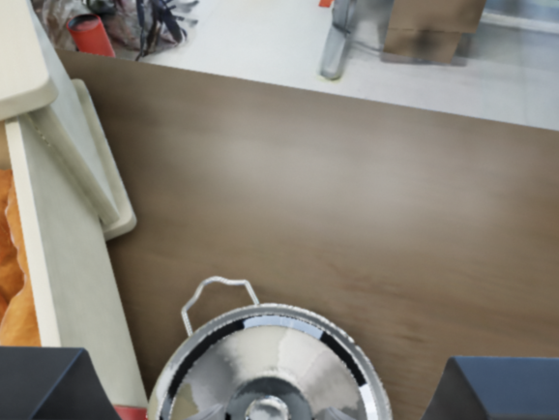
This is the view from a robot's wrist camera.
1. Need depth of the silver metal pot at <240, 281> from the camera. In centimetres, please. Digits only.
19.7
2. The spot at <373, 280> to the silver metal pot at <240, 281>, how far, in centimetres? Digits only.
7.8
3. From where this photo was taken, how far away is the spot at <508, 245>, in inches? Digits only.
9.3
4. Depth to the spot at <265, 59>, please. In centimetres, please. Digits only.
146.8
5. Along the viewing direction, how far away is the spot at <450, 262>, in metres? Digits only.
0.230
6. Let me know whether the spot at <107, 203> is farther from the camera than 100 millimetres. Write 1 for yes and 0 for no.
1
